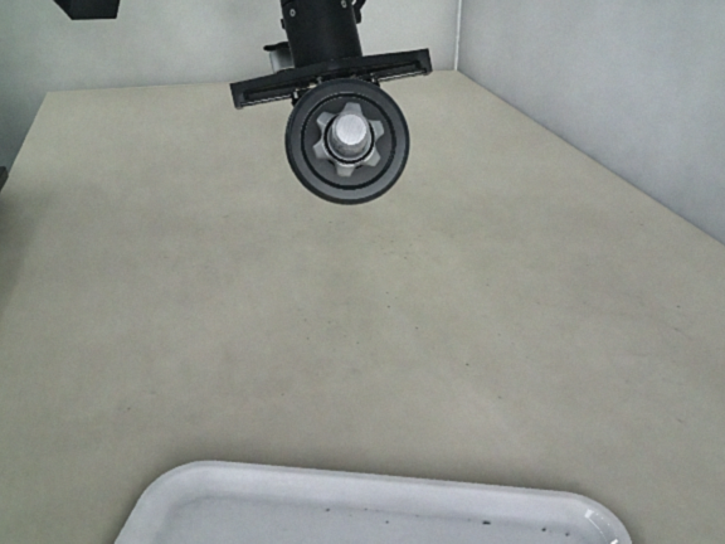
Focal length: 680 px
**How far is the spot at (380,271) away from the silver dumbbell bar at pixel (354,135) (centimeters)? No need to be exact.**
approx. 20 centimeters

**How far is the spot at (137,396) away from the spot at (614,178) (centimeters)? No need to be exact.**
approx. 60 centimeters

**How far is the spot at (400,239) away from the spot at (213,208) (centimeters)? No need to be exact.**
approx. 21 centimeters

**How far is the spot at (482,198) away from the spot at (614,495) (centimeters)? No need to be exact.**
approx. 42 centimeters

**How far does the camera sit from the silver dumbbell bar at pixel (354,135) (centimeters)? No need to be exact.**
approx. 44 centimeters

**With the spot at (137,396) as zero, what's the depth of the spot at (614,178) (centimeters)? No need to be exact.**
approx. 33 centimeters

